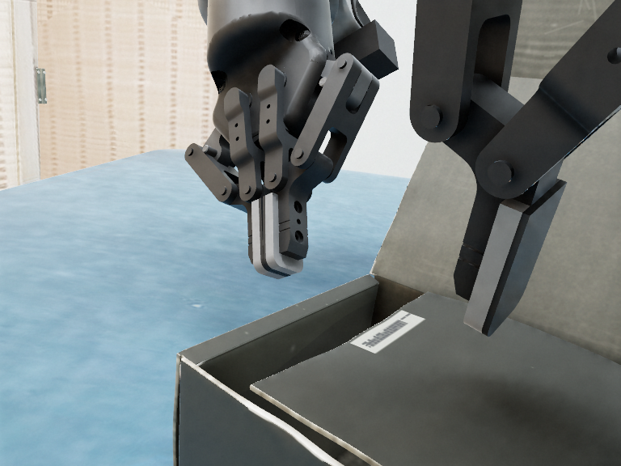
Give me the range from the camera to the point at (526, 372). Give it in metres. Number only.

0.152

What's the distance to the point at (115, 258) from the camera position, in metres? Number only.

0.440

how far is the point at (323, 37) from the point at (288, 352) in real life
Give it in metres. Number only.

0.179

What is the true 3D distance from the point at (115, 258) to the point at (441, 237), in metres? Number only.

0.319

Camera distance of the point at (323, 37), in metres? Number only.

0.279

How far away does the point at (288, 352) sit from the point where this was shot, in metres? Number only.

0.181

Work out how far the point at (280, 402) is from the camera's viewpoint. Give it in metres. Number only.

0.126

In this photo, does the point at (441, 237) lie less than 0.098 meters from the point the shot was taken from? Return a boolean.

False

